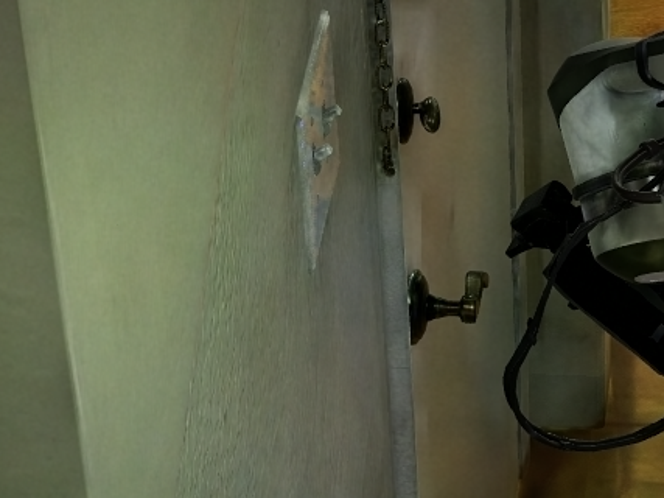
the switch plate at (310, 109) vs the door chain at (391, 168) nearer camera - The switch plate
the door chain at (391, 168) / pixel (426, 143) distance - 0.36 m
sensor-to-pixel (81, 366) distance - 1.29 m
